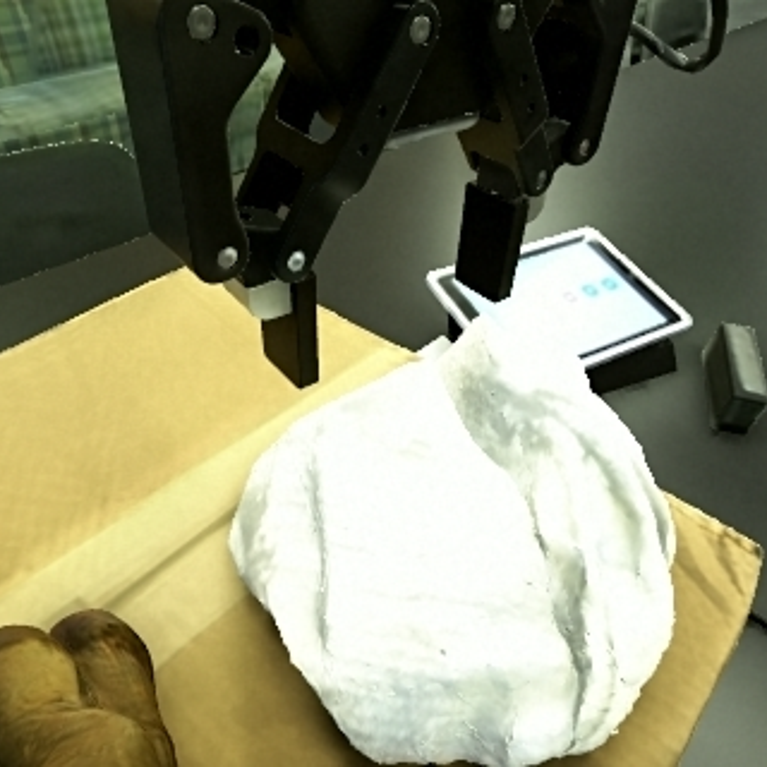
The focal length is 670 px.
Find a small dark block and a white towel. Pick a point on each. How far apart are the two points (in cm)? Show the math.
Small dark block: at (727, 394), depth ≈ 70.7 cm
White towel: at (389, 547), depth ≈ 22.6 cm
Offset across the image ≈ 38.9 cm
Depth offset = 70.7 - 22.6 = 48.1 cm
Distance = sqrt(offset across the image^2 + depth offset^2) = sqrt(38.9^2 + 48.1^2) = 61.9 cm
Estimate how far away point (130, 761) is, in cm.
17.7
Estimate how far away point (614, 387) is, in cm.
76.0
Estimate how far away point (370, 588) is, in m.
0.220
